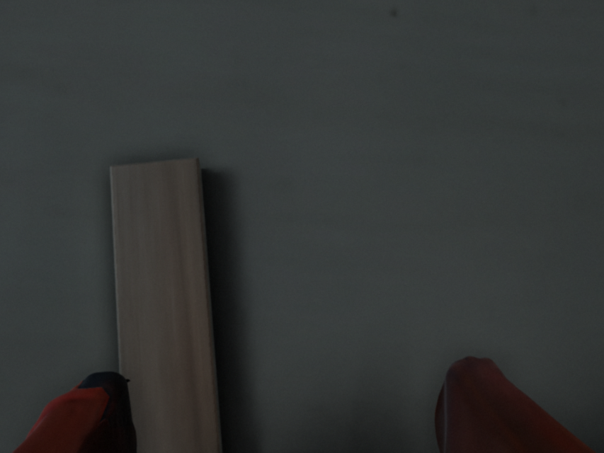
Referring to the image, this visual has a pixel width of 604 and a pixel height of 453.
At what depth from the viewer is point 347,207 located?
0.167 m

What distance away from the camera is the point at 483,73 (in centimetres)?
17.5

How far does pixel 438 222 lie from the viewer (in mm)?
167

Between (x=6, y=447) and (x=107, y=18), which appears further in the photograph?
(x=107, y=18)

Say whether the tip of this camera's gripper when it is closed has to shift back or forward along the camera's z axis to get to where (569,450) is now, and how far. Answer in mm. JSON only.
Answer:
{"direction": "back", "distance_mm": 31}

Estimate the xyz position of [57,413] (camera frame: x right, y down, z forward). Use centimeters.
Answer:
(-3.2, 2.4, 10.6)

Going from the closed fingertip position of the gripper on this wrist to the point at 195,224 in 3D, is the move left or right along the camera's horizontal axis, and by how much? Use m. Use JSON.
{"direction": "left", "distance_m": 0.019}

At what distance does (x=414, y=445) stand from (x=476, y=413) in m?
0.052

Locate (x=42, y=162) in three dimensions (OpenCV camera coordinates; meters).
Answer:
(-0.053, -0.013, 0.166)

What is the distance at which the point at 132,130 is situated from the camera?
0.169m

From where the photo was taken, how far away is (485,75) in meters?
0.175

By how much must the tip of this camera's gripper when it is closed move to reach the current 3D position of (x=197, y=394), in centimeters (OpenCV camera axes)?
(-1.7, 0.1, 2.4)

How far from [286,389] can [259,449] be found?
0.040ft

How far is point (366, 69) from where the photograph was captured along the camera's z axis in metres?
0.174

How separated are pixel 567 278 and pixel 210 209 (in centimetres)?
7.3

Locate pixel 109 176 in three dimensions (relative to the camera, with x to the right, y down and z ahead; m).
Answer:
(-0.039, -0.010, 0.166)

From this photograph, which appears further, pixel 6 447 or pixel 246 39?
pixel 246 39

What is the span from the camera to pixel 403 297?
6.40 inches

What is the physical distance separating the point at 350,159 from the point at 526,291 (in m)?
0.044

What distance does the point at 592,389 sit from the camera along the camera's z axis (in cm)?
16.0

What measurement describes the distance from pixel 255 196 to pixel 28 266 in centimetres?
4.7

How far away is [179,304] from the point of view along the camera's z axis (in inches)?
6.02

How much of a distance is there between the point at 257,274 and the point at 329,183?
0.024 metres

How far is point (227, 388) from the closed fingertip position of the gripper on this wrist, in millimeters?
34
